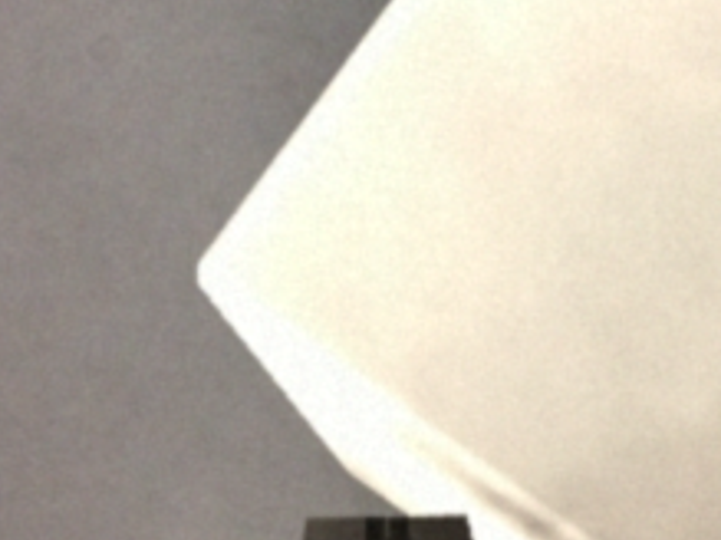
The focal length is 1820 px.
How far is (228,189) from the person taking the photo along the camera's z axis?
1.304 ft

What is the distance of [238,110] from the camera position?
400mm

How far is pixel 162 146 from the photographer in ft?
1.312

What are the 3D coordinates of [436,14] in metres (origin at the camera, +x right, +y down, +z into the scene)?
(0.006, -0.020, 0.143)

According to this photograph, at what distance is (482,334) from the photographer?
5.46 inches

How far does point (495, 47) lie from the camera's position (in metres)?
0.142

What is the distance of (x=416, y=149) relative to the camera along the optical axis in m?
0.141

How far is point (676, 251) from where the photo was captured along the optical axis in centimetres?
13.9

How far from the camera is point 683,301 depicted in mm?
138

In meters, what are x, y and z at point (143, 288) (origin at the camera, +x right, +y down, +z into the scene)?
(-0.047, 0.004, 0.395)

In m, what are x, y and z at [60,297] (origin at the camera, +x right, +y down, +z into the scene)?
(-0.064, 0.006, 0.395)

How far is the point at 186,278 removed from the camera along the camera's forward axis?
0.395 m
